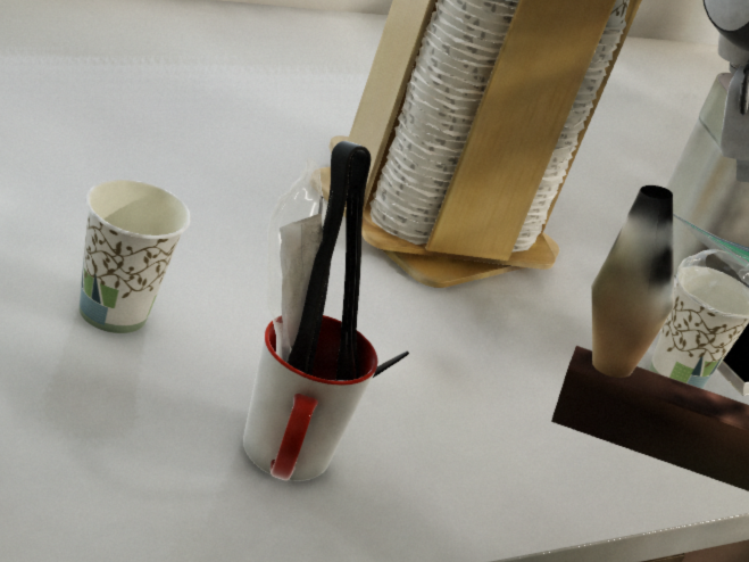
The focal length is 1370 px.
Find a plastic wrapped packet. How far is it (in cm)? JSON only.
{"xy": [294, 257], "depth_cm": 105.5}
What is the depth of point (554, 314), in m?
1.446
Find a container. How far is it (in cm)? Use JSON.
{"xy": [695, 271], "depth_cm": 134.2}
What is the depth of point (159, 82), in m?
1.606
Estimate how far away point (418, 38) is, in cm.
134.8
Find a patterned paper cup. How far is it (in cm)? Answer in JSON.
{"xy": [138, 254], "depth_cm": 112.9}
